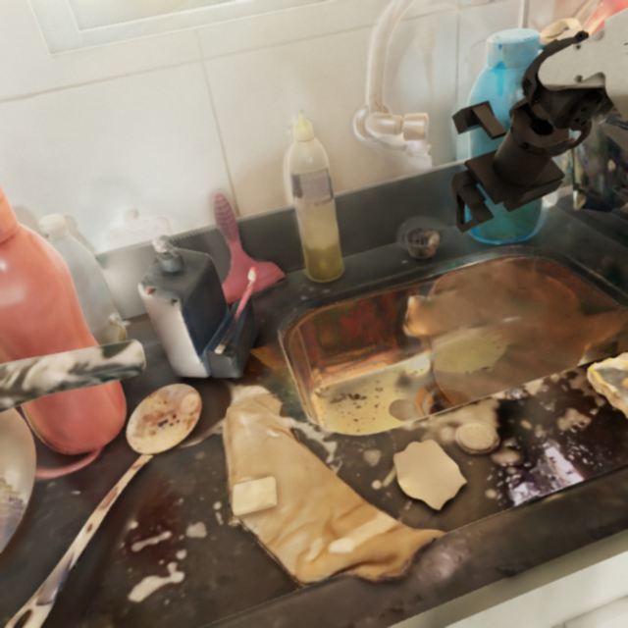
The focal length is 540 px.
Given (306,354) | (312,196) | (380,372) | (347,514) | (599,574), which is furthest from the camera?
(380,372)

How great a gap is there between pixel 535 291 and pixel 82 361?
0.78 m

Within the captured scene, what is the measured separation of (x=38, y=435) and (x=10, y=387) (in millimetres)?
315

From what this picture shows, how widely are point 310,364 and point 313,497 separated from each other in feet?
1.14

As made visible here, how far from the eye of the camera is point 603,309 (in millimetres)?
791

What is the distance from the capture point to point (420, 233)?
90.6cm

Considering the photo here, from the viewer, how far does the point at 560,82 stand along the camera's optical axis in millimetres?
495

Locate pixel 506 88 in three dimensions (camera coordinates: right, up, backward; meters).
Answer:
(0.268, 0.313, -0.750)

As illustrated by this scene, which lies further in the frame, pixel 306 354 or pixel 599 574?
pixel 306 354

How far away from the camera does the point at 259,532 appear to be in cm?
51.8

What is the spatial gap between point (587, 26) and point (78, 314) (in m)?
0.80

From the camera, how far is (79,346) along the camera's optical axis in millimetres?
589

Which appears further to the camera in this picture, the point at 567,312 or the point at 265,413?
the point at 567,312

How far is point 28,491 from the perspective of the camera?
41.8 centimetres

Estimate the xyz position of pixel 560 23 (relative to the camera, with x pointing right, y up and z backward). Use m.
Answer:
(0.350, 0.412, -0.766)

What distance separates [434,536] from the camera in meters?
0.48

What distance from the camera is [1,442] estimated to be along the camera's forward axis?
38.6cm
